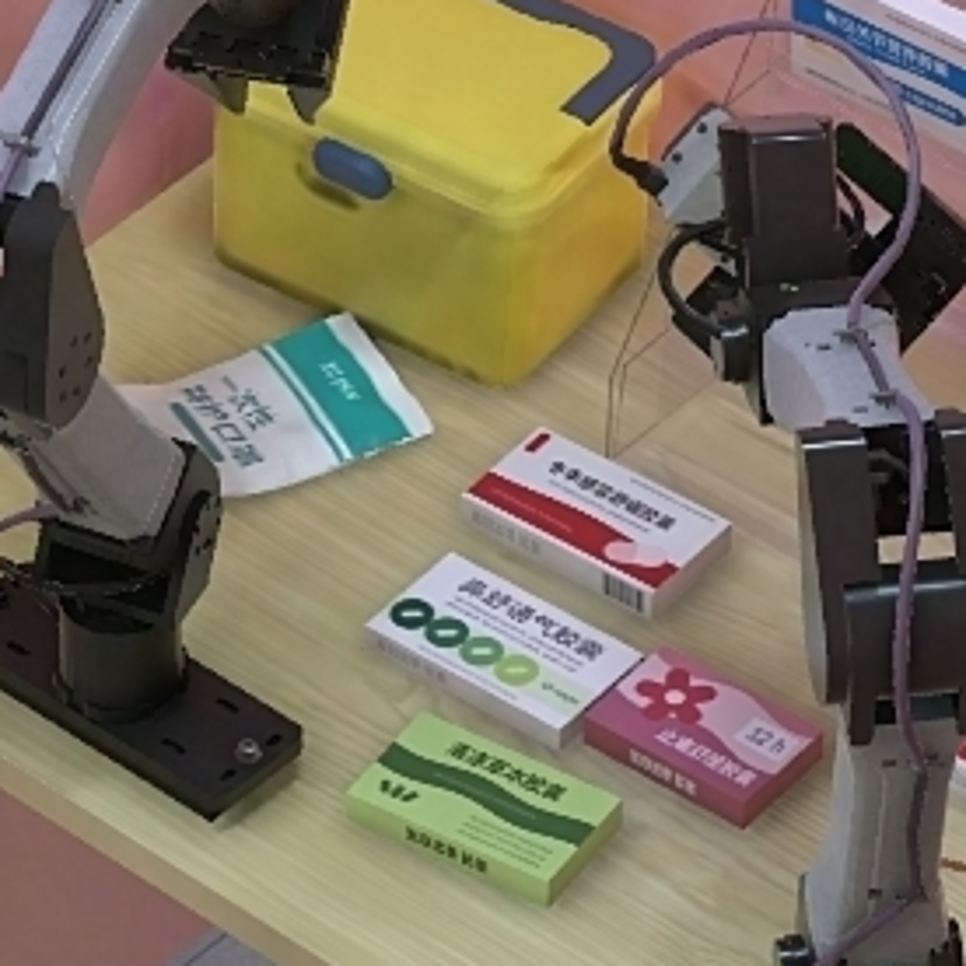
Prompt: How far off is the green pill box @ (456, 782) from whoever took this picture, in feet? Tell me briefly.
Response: Approximately 14 ft.

